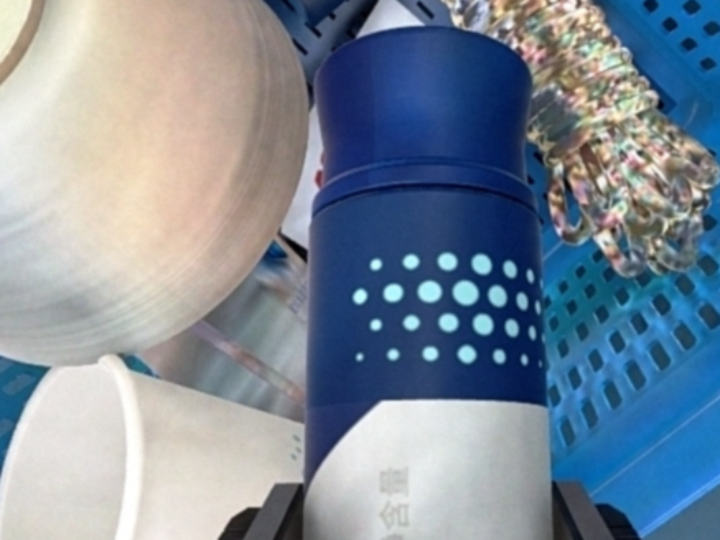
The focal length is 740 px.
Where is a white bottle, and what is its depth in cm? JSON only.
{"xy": [402, 264], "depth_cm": 13.1}
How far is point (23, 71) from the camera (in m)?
0.139
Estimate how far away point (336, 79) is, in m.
0.147
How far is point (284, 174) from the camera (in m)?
0.178
